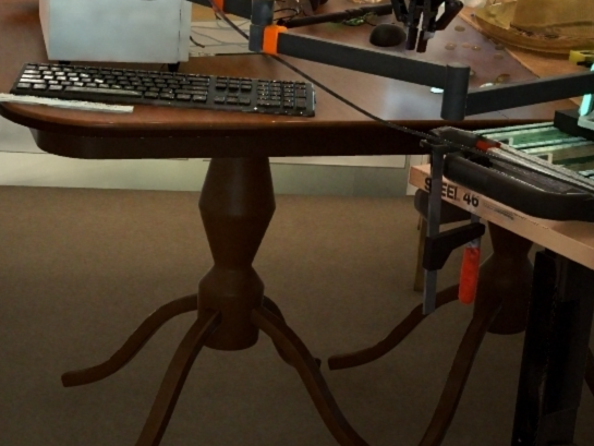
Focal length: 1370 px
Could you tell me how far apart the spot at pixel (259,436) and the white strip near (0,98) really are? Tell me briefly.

1.03 m

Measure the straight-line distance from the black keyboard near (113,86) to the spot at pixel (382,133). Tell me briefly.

Straight line: 0.41 m.

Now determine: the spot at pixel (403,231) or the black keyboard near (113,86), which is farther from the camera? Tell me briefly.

It's the spot at pixel (403,231).

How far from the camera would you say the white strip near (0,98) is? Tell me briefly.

The depth is 1.97 m.

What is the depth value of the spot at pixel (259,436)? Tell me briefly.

Approximately 2.73 m.

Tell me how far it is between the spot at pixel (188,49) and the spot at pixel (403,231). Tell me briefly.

That's roughly 1.84 m.

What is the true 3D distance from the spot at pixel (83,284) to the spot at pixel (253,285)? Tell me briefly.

About 0.91 m apart.

